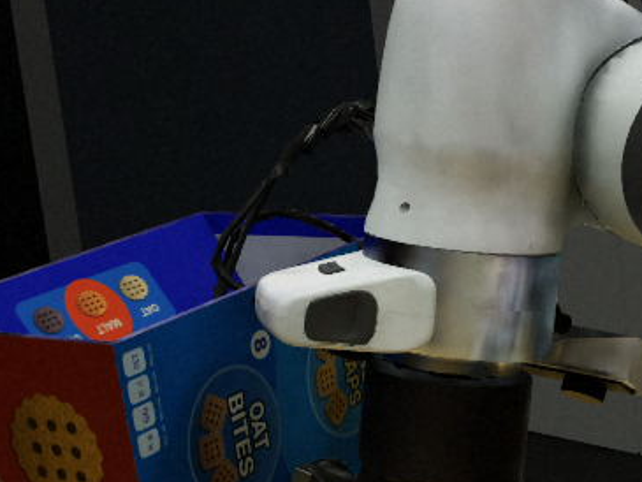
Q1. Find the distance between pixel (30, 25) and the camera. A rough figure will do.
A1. ~266 centimeters

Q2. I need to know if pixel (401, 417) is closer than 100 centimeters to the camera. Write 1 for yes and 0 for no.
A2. 1

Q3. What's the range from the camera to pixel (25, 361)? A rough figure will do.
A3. ~82 centimeters

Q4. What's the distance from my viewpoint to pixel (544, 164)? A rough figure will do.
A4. ~74 centimeters

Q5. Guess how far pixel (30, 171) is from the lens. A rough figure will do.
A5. ~268 centimeters

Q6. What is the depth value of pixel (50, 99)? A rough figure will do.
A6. ~269 centimeters

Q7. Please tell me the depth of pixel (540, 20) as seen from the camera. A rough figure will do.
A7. ~73 centimeters

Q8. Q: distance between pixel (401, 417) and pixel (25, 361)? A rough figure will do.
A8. ~18 centimeters

